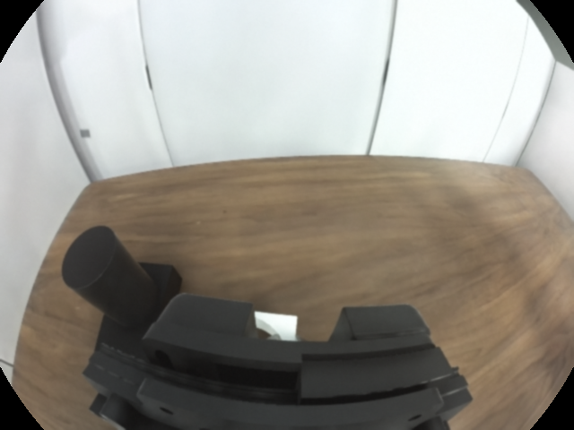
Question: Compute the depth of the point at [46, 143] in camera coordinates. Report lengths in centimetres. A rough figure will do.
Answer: ~22 centimetres.

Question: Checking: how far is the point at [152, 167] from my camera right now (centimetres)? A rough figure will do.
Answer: ~42 centimetres.

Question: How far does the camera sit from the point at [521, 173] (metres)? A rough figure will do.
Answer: ~0.44 metres.

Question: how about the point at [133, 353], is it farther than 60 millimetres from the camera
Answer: Yes.

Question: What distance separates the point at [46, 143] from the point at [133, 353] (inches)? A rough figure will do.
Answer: ~16 inches.

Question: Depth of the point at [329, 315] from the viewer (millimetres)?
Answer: ~195 millimetres.

